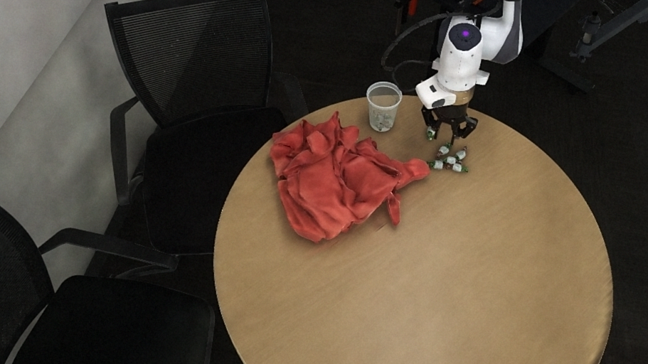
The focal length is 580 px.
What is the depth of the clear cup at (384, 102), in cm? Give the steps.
Actual size: about 13.6 cm
Opposite edges: (384, 81), (384, 131)
Size in pixels = 131 - 81 = 50 px
Distance from the camera = focal length * actual size / size in pixels = 580 * 13.6 / 50 = 157.8 cm
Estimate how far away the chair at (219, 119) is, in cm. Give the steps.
Actual size: about 57.9 cm
Opposite edges: (110, 137), (306, 105)
Size in pixels = sqrt((306 - 110)^2 + (137 - 105)^2) = 199 px
Distance from the camera = focal length * actual size / size in pixels = 580 * 57.9 / 199 = 168.8 cm
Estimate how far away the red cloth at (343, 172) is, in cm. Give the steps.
Actual size: about 29.7 cm
Opposite edges: (278, 189), (397, 160)
Size in pixels = sqrt((397 - 278)^2 + (189 - 160)^2) = 122 px
Distance from the camera = focal length * actual size / size in pixels = 580 * 29.7 / 122 = 141.2 cm
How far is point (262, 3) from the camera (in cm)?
168.4
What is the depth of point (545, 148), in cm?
243.2
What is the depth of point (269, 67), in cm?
180.6
